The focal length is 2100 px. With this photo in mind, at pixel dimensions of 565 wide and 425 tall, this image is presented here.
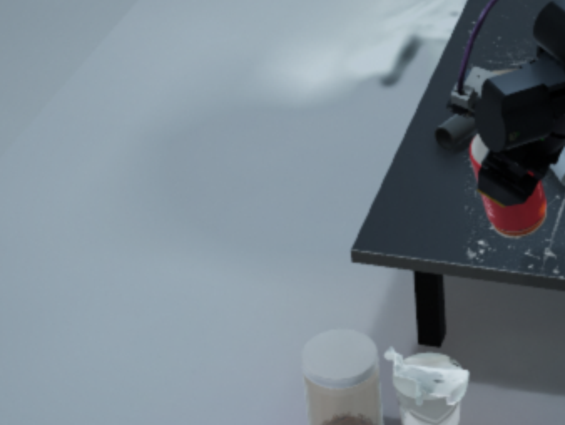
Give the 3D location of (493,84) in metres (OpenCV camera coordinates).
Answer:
(0.210, -0.127, 2.086)

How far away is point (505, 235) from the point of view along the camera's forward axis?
2.358 metres

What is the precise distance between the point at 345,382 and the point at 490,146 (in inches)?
16.16

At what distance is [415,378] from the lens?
94.48 inches

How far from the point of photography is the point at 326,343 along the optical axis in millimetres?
2449

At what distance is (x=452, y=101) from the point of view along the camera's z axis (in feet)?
7.198

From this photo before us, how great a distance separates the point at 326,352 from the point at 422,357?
0.110 m

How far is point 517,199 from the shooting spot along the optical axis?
87.60 inches

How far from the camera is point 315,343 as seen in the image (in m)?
2.451

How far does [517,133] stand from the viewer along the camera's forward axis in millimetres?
2088

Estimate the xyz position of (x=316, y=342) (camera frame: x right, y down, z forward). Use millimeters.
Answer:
(40, 151, 2453)

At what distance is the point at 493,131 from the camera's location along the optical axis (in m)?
2.100
